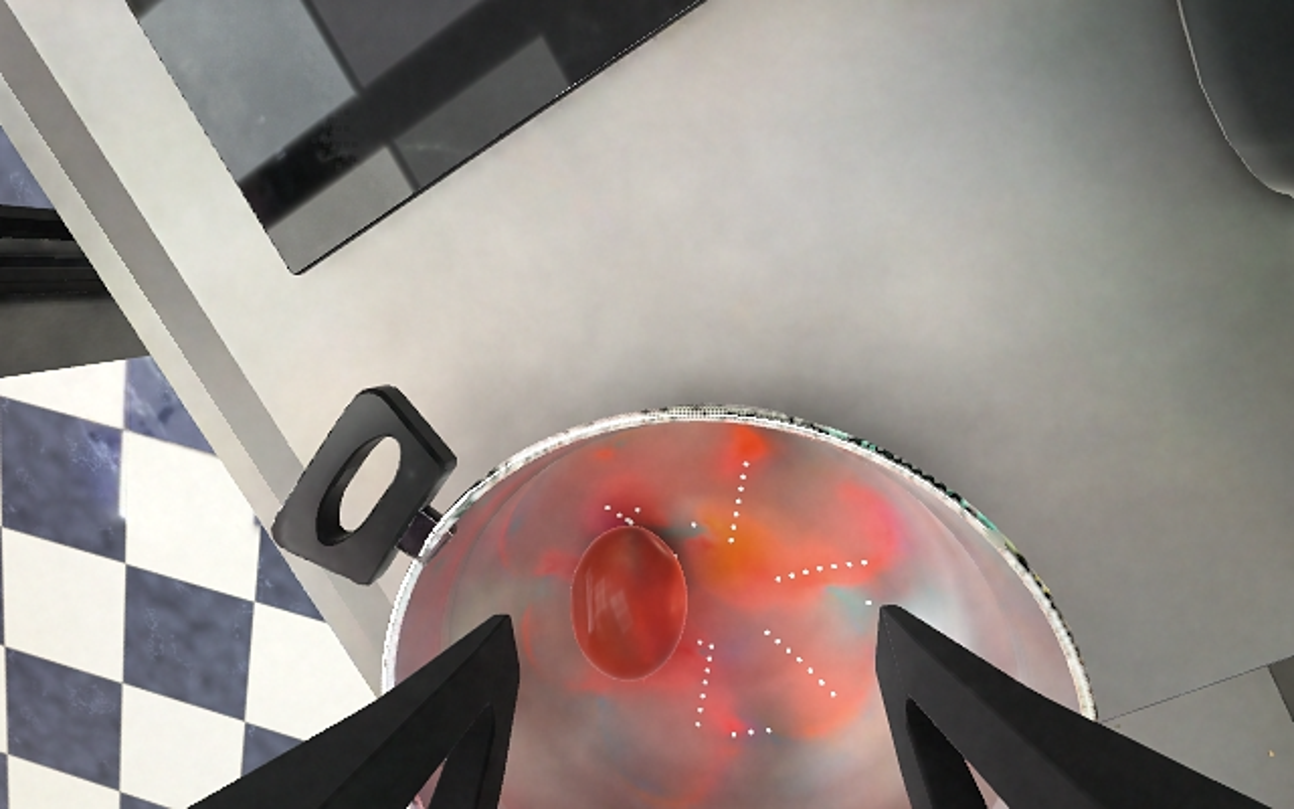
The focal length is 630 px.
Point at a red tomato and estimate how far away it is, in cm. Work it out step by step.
Location: (629, 627)
Opposite edges: (628, 525), (628, 681)
Size in the image = 681 − 525 = 156 px
Actual size ≈ 6.8 cm
Distance = focal length × actual size ÷ size in the image = 630 × 6.8 ÷ 156 = 27.5 cm
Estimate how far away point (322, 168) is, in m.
0.328
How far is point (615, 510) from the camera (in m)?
0.312
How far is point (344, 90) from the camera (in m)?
0.318
